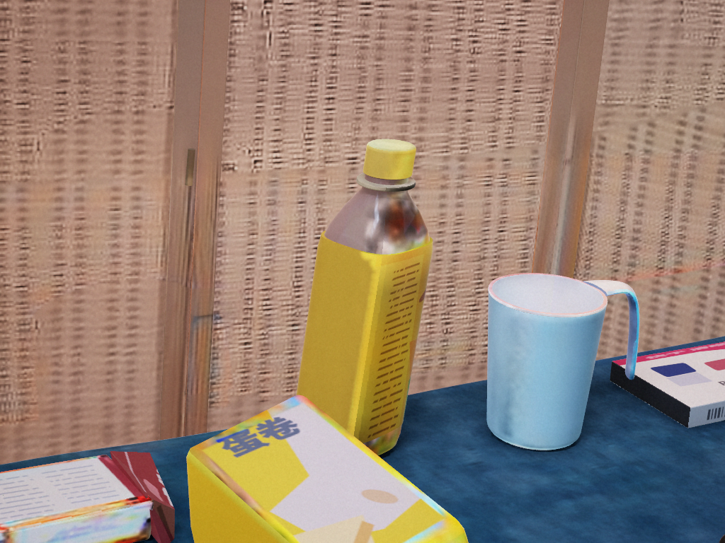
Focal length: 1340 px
[request] Check whether the distance from the camera to the light blue cup near <541, 342> is below 200 centimetres. Return JSON.
[reply] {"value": true}
[request] Does pixel <623, 242> lie farther from the camera than the yellow drink bottle near <384, 255>? Return JSON.
[reply] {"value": true}
[request] Is pixel <278, 494> nearer the camera than pixel <83, 435>, or is it the reverse? Return JSON.
[reply] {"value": "pixel <278, 494>"}
[request] What is the Euclidean distance between pixel <623, 242> and the yellow drink bottle near <384, 255> (cm)? Return JSON.
[reply] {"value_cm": 93}
[request] Estimate the extra distance from the camera to pixel <510, 254> compared with pixel <160, 112>. (Unit: cm) Return JSON.
[reply] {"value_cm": 24}
[request] please estimate depth for pixel <653, 281>
(Unit: cm) Return JSON.
[reply] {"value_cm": 169}
[request] Any idea how far the light blue cup near <541, 342> is from pixel <653, 281> (cm)? Return JSON.
[reply] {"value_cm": 88}
[request] Need depth of pixel <593, 40> from the camera. (Unit: cm) Return JSON.
[reply] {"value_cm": 158}
